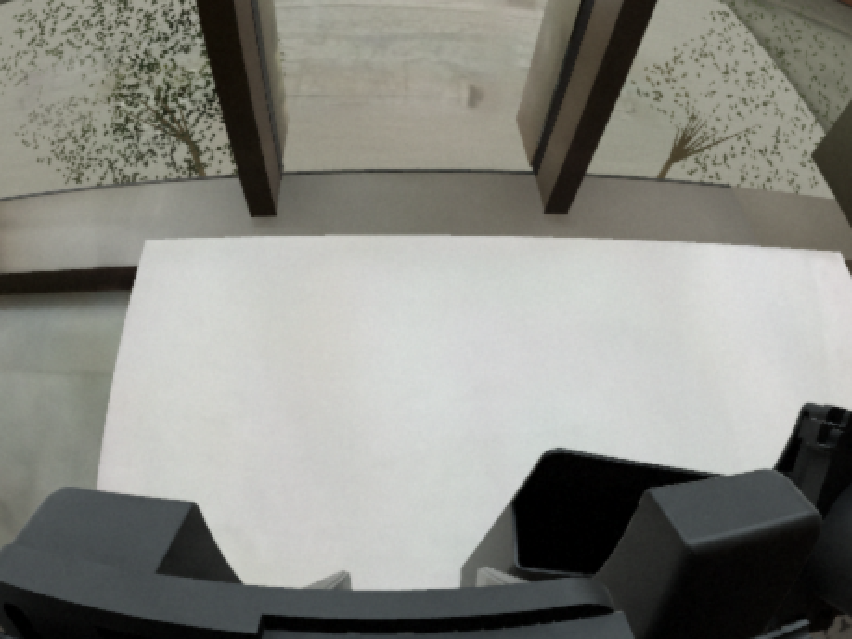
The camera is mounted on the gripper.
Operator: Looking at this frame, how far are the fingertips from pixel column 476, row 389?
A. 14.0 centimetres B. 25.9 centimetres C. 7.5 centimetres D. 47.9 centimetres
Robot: B
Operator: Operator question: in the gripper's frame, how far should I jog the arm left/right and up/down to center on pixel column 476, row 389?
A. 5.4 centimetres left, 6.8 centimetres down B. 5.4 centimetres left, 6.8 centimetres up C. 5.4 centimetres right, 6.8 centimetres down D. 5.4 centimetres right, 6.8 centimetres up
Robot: C
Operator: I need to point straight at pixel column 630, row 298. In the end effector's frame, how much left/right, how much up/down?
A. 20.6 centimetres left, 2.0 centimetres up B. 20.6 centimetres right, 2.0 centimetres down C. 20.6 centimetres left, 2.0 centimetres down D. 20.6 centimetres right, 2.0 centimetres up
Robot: B
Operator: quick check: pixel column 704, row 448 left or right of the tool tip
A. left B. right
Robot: B
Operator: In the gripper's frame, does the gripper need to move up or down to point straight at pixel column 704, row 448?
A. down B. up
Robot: A
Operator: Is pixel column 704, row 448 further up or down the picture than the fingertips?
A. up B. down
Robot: A
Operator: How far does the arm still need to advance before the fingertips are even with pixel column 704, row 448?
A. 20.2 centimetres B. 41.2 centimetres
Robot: A
